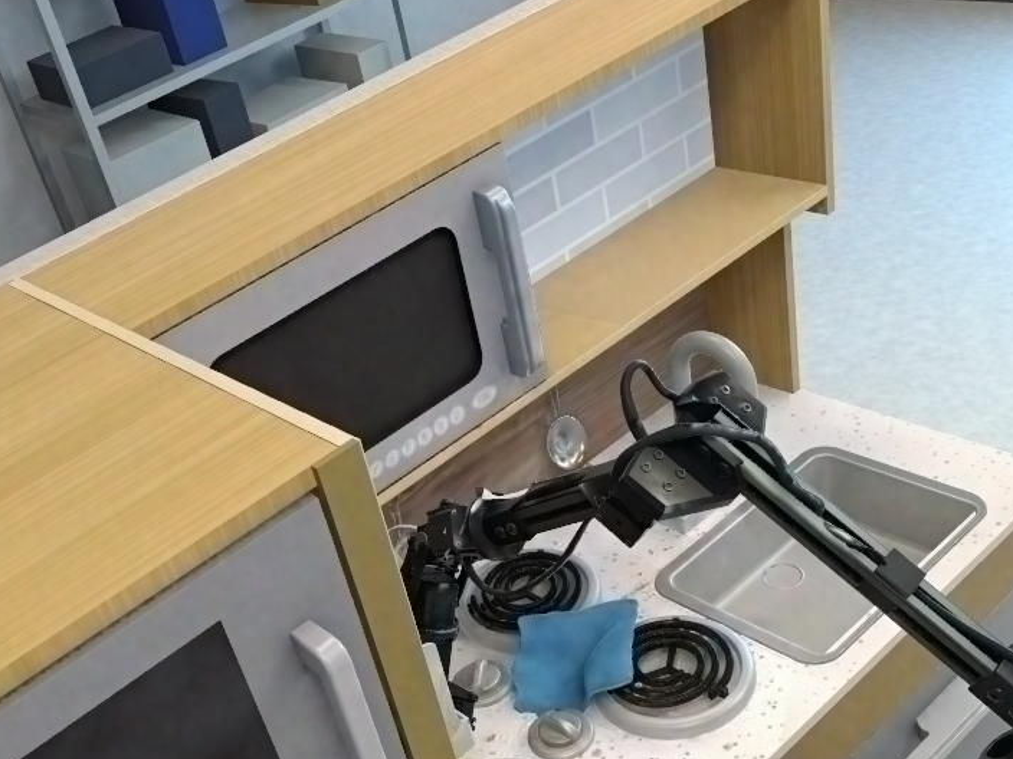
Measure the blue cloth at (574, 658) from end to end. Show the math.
Physical size ≈ 10.3 cm
Edge pixels: (514, 664), (631, 653)
Size in pixels = sqrt((631 - 514)^2 + (664 - 653)^2) = 118 px
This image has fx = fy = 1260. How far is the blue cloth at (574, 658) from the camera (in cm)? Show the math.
Distance = focal length * physical size / size in pixels = 1260 * 10.3 / 118 = 110.0 cm
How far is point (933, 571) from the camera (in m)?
1.07
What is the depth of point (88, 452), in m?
0.64
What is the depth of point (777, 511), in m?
0.68
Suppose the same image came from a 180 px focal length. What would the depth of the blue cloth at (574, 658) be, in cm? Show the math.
Distance = focal length * physical size / size in pixels = 180 * 10.3 / 118 = 15.7 cm
